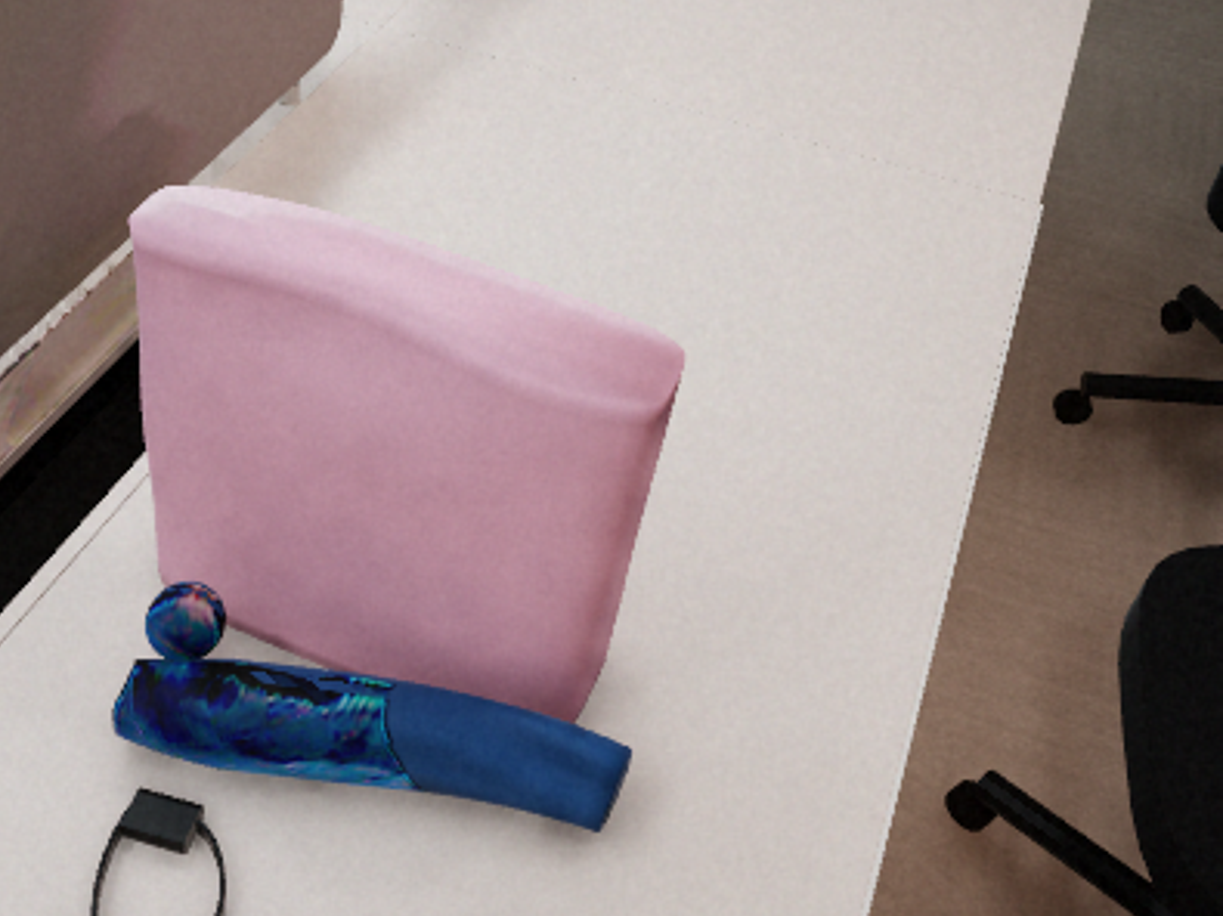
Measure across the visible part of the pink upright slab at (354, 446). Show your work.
Physical size ≈ 31.0 cm
Endpoints: (142, 390), (640, 523)
Size in the image = √((640 - 142)² + (523 - 390)²) = 515 px
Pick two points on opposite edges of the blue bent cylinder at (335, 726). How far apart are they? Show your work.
Physical size ≈ 28.0 cm
Endpoints: (157, 659), (603, 828)
Size in the image = √((603 - 157)² + (828 - 659)²) = 477 px
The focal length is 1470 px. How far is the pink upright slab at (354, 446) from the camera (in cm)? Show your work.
Distance = focal length × physical size / size in the image = 1470 × 31.0 / 515 = 88.5 cm
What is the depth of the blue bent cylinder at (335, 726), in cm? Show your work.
Distance = focal length × physical size / size in the image = 1470 × 28.0 / 477 = 86.3 cm
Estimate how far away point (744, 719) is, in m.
0.936
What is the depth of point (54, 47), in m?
1.041
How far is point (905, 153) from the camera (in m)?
1.463
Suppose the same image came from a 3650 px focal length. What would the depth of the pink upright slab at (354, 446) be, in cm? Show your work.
Distance = focal length × physical size / size in the image = 3650 × 31.0 / 515 = 219.7 cm
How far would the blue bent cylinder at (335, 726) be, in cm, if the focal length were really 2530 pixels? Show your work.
Distance = focal length × physical size / size in the image = 2530 × 28.0 / 477 = 148.5 cm
